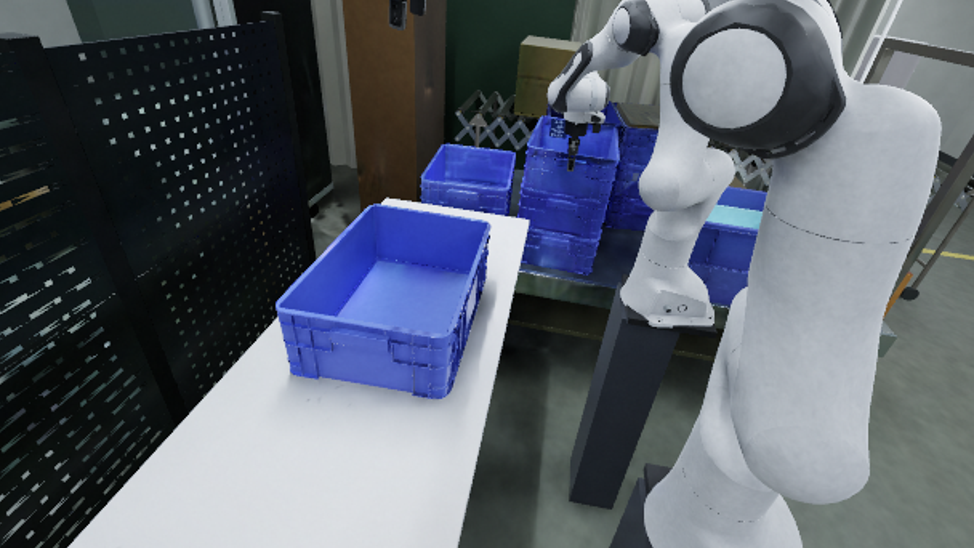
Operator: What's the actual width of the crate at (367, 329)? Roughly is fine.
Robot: 0.37 m
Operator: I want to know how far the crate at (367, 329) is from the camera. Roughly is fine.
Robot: 0.74 m
